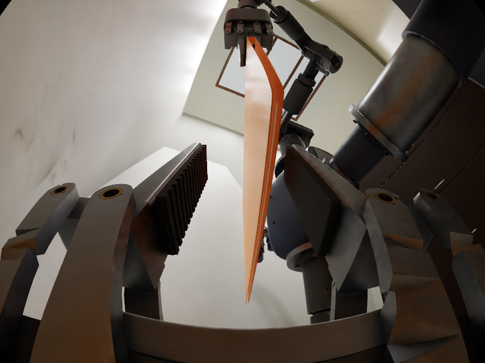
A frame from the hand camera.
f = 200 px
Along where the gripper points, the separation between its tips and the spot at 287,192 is 376 millimeters.
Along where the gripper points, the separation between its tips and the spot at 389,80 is 240 millimeters.
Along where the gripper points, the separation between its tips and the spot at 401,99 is 210 millimeters.
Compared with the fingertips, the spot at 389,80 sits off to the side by 286 millimeters to the right.
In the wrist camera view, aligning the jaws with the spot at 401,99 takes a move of 297 millimeters to the right and 67 millimeters up.
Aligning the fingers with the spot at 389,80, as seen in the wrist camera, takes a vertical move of 103 millimeters up.
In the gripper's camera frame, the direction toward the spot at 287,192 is down.
